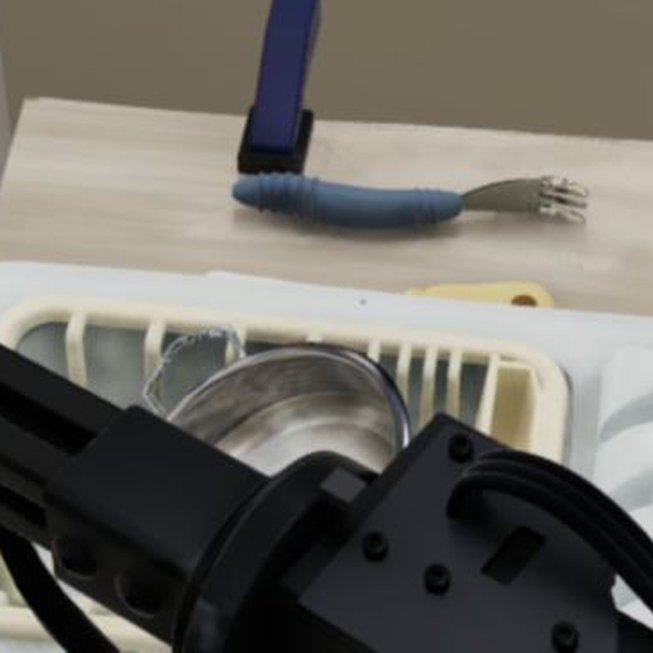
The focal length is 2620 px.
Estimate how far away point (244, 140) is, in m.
1.030
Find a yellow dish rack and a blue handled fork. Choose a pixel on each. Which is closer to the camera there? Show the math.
Yellow dish rack: pixel (528, 399), depth ≈ 83.7 cm
Blue handled fork: pixel (360, 208), depth ≈ 99.2 cm
Comparison: 83.7 < 99.2
Closer: yellow dish rack
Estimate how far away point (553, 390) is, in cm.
83.0
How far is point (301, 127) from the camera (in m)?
1.036
